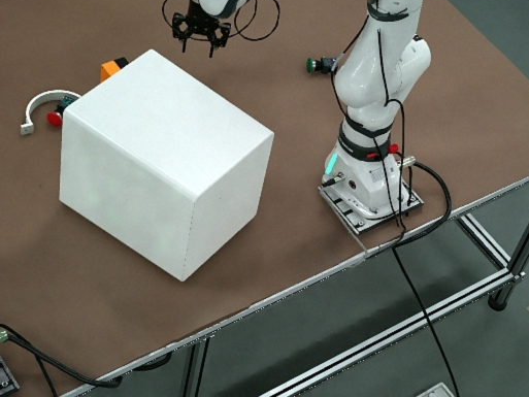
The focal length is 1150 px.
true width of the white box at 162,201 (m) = 0.5
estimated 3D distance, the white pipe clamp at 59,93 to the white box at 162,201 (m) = 0.6
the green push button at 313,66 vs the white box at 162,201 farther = green push button
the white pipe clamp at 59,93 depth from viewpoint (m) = 2.8
